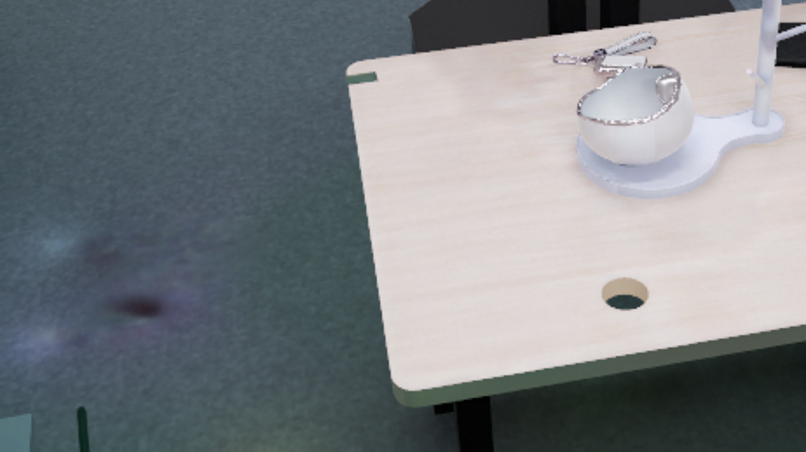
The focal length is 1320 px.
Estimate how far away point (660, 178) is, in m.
1.509
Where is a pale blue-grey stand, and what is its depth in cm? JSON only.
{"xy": [688, 168], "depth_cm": 152.4}
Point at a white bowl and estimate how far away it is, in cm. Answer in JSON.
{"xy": [632, 124], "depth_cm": 145.5}
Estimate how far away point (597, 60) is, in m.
1.734
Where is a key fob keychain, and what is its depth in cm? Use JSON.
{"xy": [616, 58], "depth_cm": 171.7}
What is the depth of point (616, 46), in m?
1.747
